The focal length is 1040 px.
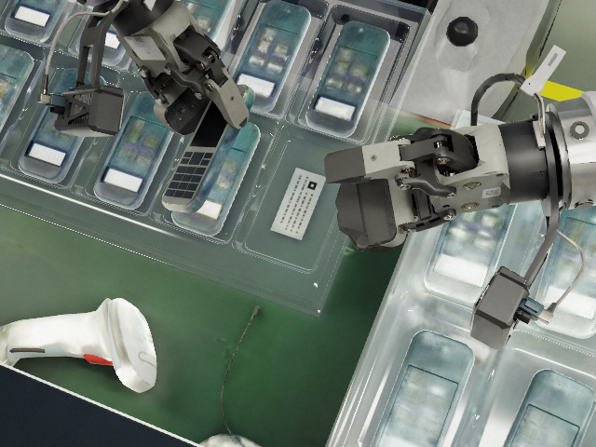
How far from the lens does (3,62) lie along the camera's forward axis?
113.5 centimetres

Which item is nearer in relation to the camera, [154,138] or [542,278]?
[542,278]

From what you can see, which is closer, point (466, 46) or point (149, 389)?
point (149, 389)

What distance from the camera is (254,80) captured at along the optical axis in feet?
3.60

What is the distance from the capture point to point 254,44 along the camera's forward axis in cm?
111.0

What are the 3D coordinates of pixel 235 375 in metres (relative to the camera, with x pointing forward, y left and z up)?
(1.007, 0.061, -0.147)

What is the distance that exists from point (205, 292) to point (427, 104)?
2.185 feet

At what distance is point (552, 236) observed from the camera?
2.309 feet

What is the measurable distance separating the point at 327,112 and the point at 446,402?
0.36m

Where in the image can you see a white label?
(302,210)

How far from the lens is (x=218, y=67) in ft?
2.88

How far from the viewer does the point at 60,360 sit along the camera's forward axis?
1.03m

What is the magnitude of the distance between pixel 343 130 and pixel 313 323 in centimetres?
19.9

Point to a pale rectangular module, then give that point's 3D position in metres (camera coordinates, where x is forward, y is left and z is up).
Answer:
(425,371), at (0.837, -0.102, -0.118)

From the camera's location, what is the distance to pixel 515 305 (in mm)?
673

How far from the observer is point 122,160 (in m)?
1.08

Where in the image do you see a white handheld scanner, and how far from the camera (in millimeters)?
[94, 341], 991 millimeters

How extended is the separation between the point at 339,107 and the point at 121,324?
312 millimetres

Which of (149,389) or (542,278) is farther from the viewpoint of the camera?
(149,389)

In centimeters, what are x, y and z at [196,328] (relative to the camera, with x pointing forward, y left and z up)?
(102.8, 9.9, -10.3)
